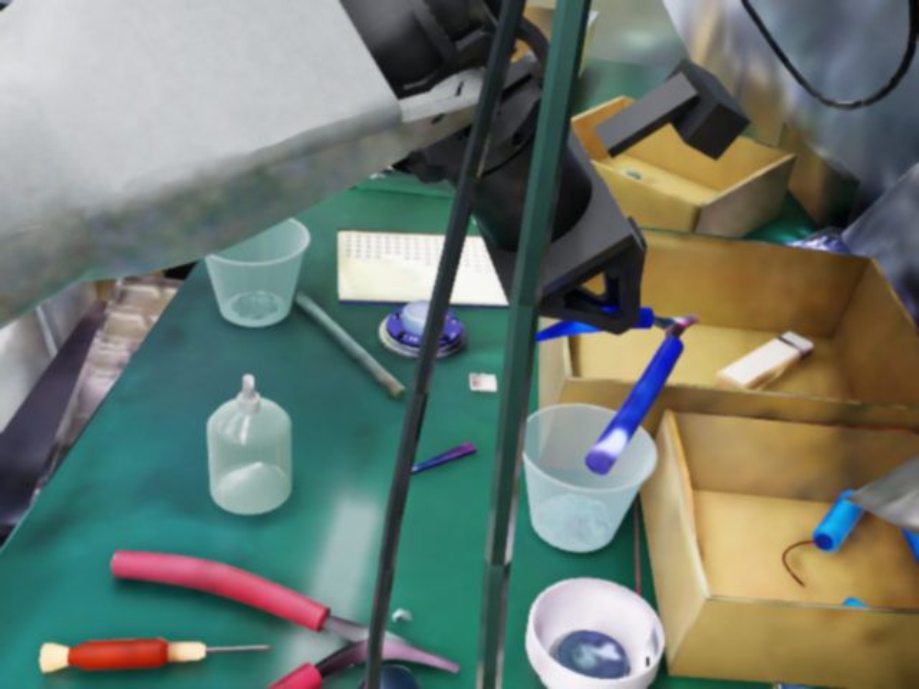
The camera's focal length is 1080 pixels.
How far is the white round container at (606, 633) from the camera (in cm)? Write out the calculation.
Physical size ≈ 6.7 cm
Edge pixels: (527, 633), (663, 633)
Apparent size = 663 - 527 = 136 px
Distance = focal length × physical size / apparent size = 1080 × 6.7 / 136 = 53.2 cm
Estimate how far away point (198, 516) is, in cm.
59.8
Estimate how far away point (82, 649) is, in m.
0.50
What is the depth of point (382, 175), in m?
0.98
